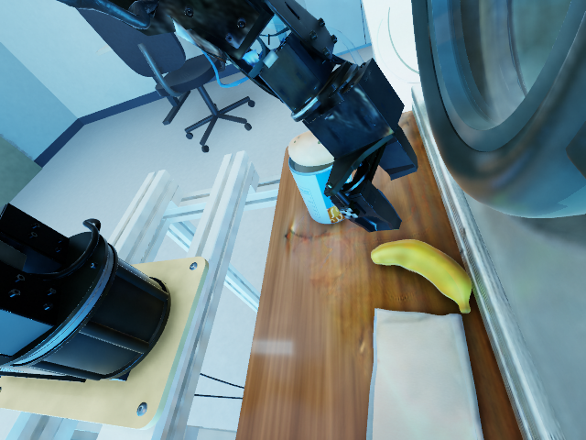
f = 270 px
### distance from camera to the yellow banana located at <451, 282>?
0.221 m

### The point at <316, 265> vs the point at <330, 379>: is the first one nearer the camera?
No

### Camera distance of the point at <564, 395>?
0.134 m

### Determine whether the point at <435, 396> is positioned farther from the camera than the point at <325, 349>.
No

